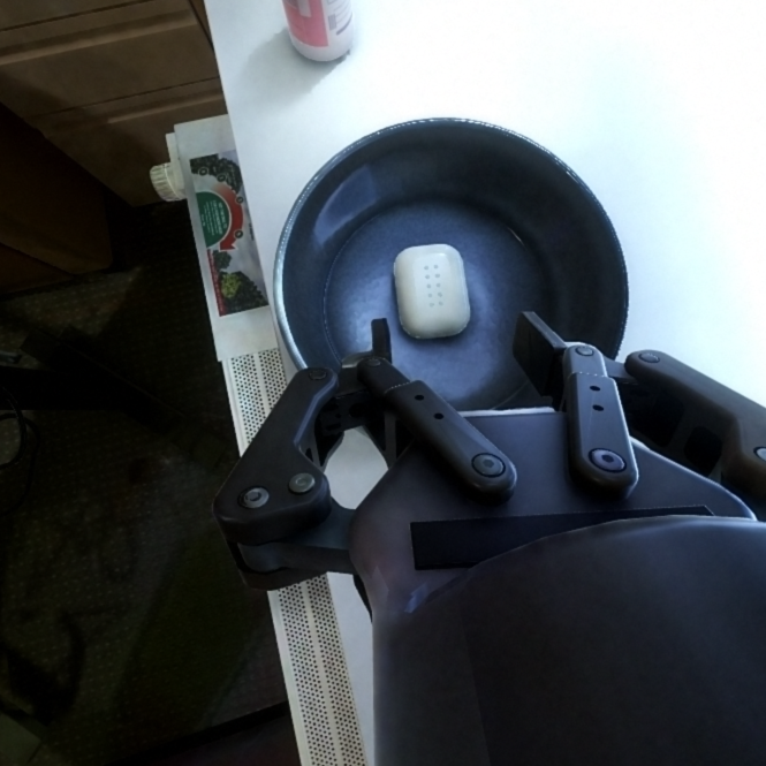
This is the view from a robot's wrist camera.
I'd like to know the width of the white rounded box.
0.045 meters
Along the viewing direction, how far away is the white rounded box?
0.227 meters
